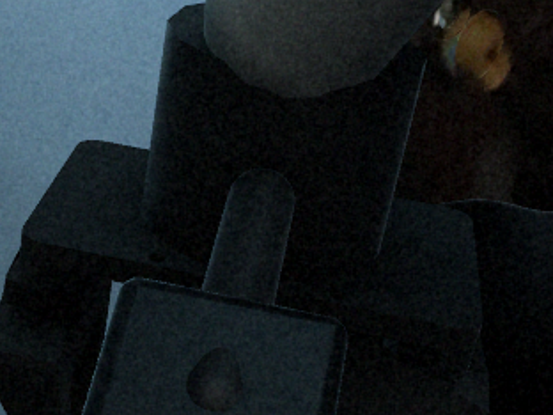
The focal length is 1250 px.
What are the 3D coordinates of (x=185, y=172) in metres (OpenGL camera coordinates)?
(-0.020, 0.007, -0.272)

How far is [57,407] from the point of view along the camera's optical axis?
0.951ft

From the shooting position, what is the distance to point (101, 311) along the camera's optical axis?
334 mm

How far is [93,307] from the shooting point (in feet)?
1.043

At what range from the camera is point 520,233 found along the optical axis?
1.277 metres

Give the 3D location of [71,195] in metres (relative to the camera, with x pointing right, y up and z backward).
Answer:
(-0.049, 0.003, -0.295)

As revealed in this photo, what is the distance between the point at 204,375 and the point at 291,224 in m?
0.065

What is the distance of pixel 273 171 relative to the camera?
0.863 ft

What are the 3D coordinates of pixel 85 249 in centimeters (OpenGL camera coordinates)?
(-4.2, -0.9, -27.1)

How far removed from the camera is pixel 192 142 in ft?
0.882

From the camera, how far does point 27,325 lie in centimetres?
29.3

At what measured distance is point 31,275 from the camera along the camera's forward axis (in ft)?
0.899

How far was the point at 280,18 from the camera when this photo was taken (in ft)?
0.812

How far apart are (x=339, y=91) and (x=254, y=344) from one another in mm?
64
